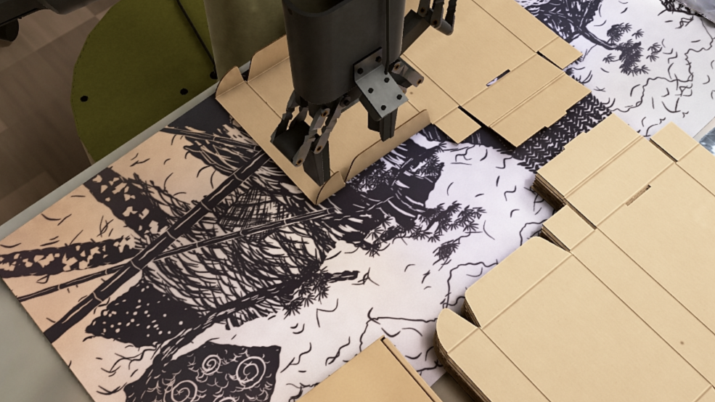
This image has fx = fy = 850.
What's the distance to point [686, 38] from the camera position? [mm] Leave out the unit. 998
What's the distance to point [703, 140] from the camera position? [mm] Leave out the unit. 924
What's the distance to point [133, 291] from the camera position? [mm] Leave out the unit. 812
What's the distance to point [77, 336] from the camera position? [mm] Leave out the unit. 788
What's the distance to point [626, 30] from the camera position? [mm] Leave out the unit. 1001
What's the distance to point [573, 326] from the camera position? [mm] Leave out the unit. 779
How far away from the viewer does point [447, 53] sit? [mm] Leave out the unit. 972
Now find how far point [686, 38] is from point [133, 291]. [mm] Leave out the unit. 690
